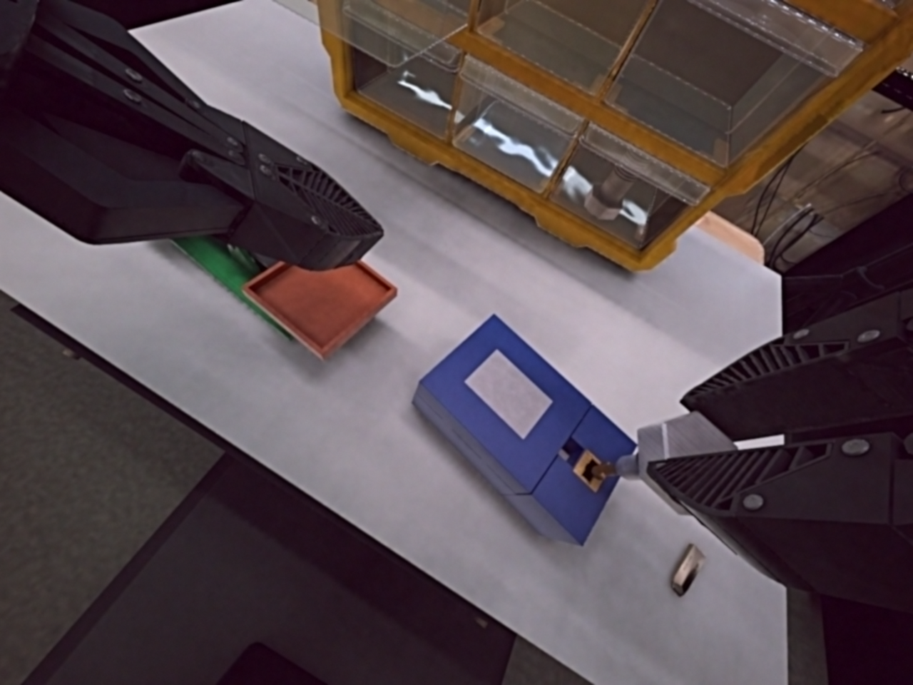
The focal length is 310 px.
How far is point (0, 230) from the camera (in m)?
0.226
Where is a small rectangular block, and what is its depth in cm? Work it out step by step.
Location: (686, 568)
Opposite edges: (675, 592), (698, 548)
Apparent size = √((698 − 675)² + (592 − 548)²) = 50 px
Actual size ≈ 3.8 cm
Distance = focal length × actual size / apparent size = 310 × 3.8 / 50 = 23.6 cm
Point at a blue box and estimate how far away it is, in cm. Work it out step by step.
Location: (514, 453)
Opposite edges: (445, 357), (605, 505)
Apparent size = √((605 − 445)² + (505 − 357)²) = 218 px
Actual size ≈ 13.0 cm
Distance = focal length × actual size / apparent size = 310 × 13.0 / 218 = 18.5 cm
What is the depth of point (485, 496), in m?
0.222
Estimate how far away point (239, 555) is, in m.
0.461
